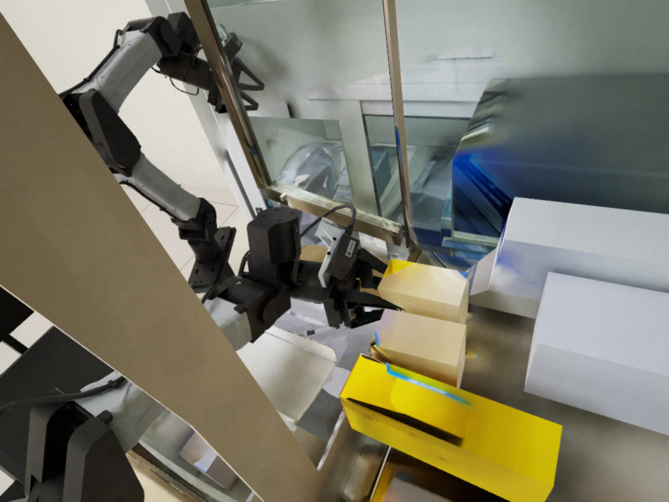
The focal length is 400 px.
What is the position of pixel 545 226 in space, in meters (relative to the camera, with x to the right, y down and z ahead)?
(0.244, -0.028, 0.465)

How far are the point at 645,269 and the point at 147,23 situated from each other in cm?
85.1

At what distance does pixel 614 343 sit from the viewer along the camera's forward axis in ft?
1.257

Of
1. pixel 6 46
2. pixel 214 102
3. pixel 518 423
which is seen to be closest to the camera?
pixel 6 46

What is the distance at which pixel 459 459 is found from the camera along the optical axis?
0.380m

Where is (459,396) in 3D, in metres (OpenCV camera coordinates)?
(0.122, 0.142, 0.391)

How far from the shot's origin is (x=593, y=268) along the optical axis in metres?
0.438

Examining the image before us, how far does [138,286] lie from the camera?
20.1 centimetres

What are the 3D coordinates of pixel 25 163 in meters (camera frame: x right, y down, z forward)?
(-0.115, -0.032, 0.149)

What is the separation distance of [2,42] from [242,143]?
650 mm

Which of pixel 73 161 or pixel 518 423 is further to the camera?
pixel 518 423

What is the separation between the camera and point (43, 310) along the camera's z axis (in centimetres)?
16.4

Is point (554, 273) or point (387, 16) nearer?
point (387, 16)

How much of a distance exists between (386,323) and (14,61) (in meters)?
0.395

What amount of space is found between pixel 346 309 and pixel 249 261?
0.146m

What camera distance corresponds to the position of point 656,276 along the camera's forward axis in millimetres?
412

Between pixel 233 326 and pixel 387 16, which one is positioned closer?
pixel 387 16

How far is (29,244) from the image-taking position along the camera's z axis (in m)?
0.155

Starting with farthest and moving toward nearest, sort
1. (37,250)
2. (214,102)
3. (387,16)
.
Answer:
1. (214,102)
2. (387,16)
3. (37,250)

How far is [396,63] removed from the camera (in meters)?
0.454

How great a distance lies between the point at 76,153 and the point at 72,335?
0.079 m

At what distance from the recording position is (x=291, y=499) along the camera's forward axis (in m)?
0.408

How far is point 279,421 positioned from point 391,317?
179 mm
